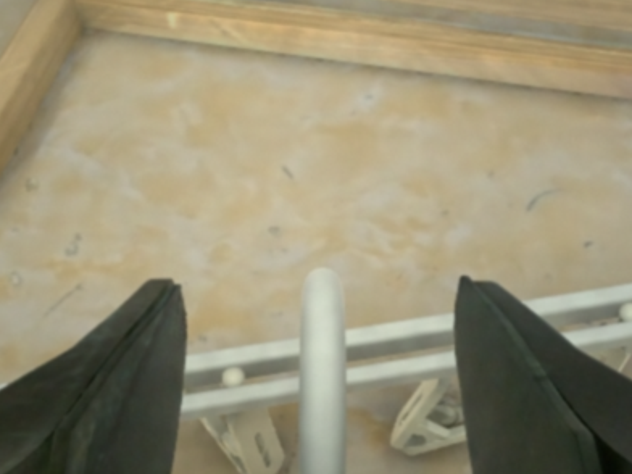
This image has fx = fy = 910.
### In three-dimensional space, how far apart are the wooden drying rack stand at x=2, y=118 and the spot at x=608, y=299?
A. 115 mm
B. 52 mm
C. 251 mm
C

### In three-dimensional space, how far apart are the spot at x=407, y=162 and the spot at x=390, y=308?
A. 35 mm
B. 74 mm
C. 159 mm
B

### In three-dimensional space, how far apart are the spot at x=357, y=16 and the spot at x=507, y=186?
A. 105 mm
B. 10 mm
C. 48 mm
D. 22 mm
A

